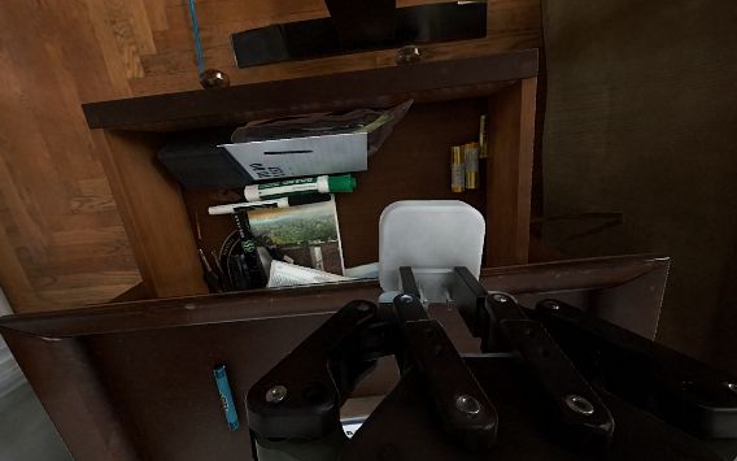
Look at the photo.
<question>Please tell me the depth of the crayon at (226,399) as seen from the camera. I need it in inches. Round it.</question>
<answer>I'd estimate 11 inches.</answer>
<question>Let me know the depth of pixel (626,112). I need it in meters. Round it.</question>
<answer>Depth: 0.50 meters.</answer>
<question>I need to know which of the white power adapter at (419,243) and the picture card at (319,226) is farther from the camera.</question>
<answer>It would be the picture card.</answer>
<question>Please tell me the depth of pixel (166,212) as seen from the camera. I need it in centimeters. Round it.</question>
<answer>Estimated at 31 centimeters.</answer>
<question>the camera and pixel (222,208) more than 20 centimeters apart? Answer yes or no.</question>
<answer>Yes</answer>
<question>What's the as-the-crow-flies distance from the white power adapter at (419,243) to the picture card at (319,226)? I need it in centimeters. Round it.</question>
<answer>Just about 19 centimeters.</answer>
